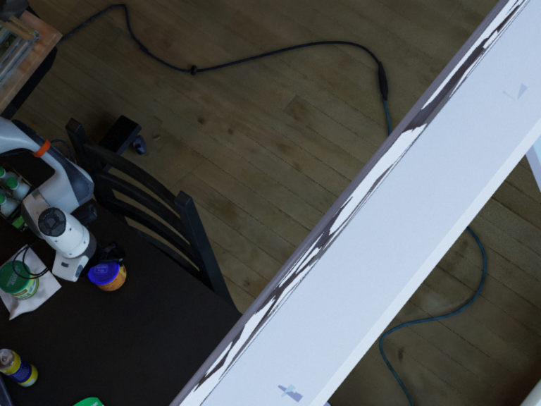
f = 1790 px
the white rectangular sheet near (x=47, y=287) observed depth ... 4.54 m
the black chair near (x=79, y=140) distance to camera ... 4.38 m
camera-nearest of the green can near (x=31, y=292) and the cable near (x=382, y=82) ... the green can
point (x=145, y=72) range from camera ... 5.59 m
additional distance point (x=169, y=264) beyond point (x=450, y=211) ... 1.57 m
